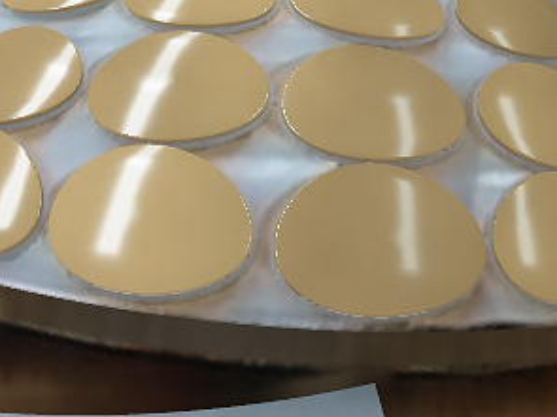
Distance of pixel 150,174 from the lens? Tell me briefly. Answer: About 0.106 m.
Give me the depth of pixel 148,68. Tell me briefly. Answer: Close to 0.117 m.
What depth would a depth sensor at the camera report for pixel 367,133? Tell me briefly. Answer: About 0.111 m.
